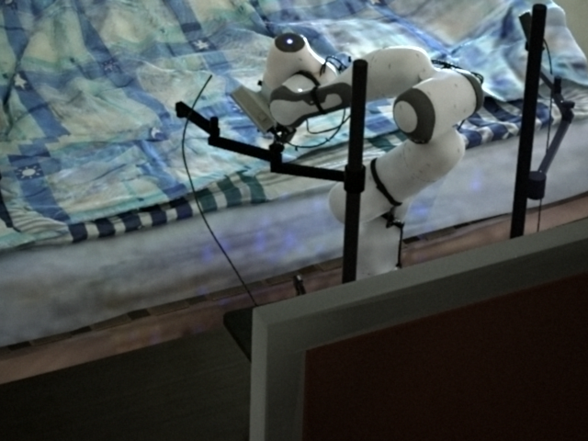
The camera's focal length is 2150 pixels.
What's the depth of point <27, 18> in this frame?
5.69 meters.

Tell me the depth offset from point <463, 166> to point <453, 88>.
-0.78 meters.

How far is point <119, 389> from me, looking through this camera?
6.26 meters.

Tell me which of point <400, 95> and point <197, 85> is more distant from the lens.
Point <197, 85>.

